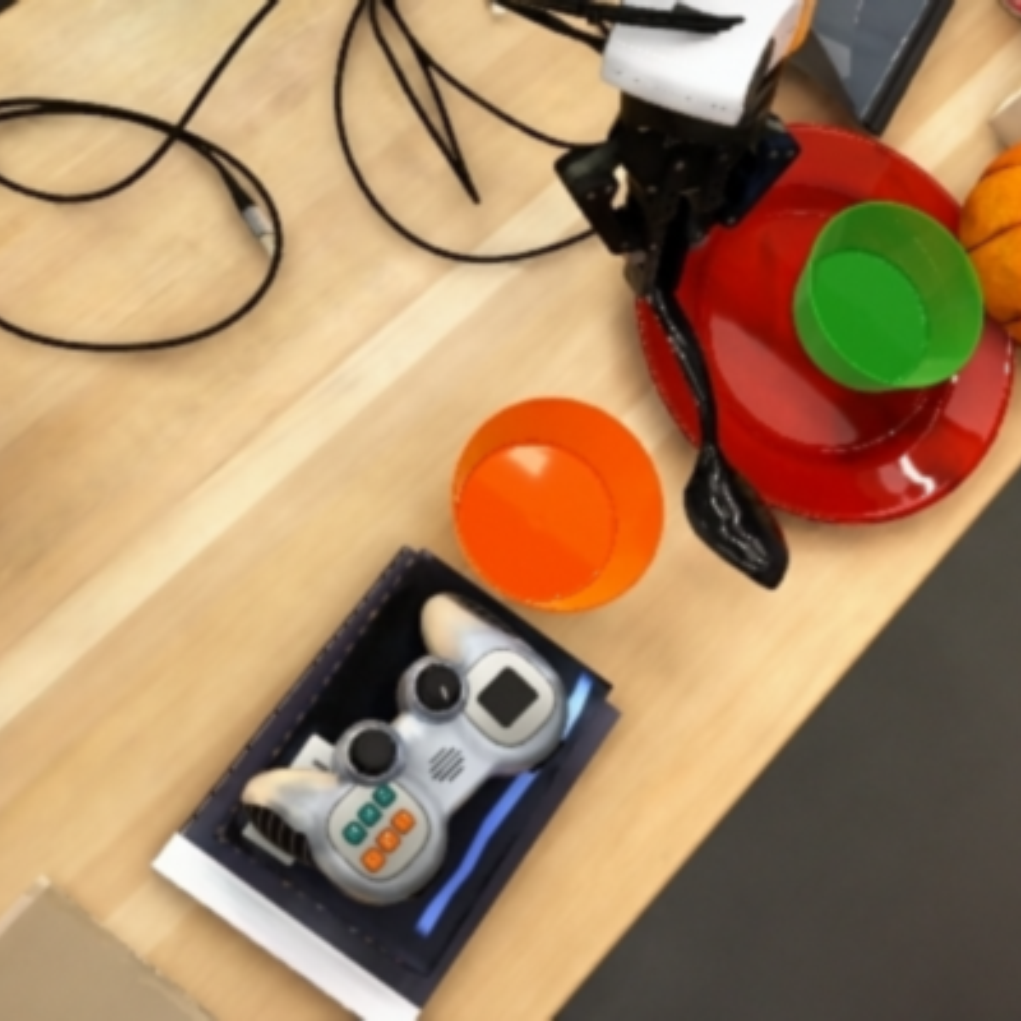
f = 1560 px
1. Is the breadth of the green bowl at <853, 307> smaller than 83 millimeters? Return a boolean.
False
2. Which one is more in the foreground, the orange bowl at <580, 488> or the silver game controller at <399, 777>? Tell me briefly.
Closer: the silver game controller
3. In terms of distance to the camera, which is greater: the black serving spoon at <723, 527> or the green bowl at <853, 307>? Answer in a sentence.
The green bowl is further.
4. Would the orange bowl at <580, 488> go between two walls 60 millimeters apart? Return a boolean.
False
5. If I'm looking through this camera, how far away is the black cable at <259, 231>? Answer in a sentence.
The camera is 854 millimeters from the black cable at <259, 231>.
